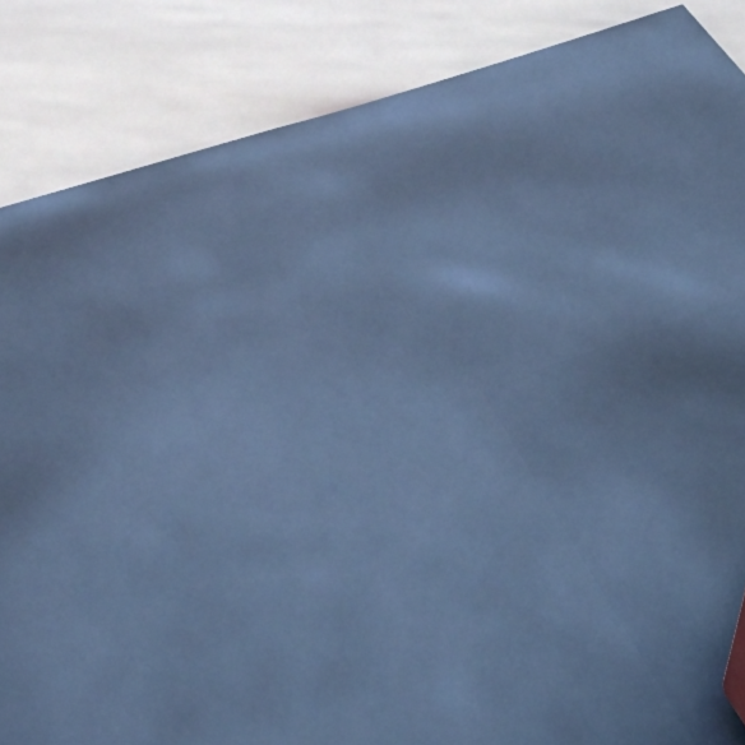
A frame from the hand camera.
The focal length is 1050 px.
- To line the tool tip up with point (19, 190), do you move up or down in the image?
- In the camera picture, the jaws need to travel toward point (19, 190) by going up.
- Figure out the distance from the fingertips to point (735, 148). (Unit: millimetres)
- Point (735, 148) is located 71 mm from the end effector's fingertips.
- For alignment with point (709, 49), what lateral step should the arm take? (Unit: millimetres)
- The lateral offset of point (709, 49) from the gripper fingertips is 47 mm right.
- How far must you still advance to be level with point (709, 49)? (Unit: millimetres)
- The remaining forward travel before the fingers are even with point (709, 49) is 58 mm.
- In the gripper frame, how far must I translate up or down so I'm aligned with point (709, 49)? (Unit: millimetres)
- In the tool frame, the up-or-down offset from the tool line to point (709, 49) is 34 mm up.
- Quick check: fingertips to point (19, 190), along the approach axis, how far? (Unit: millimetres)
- The remaining forward travel before the fingers are even with point (19, 190) is 44 mm.
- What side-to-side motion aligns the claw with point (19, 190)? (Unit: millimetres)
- With respect to the gripper tips, the lateral displacement of point (19, 190) is 29 mm left.
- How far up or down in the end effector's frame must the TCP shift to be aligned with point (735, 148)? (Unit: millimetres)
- The up/down move of the end effector in its own frame that lines it up with point (735, 148) is 24 mm up.
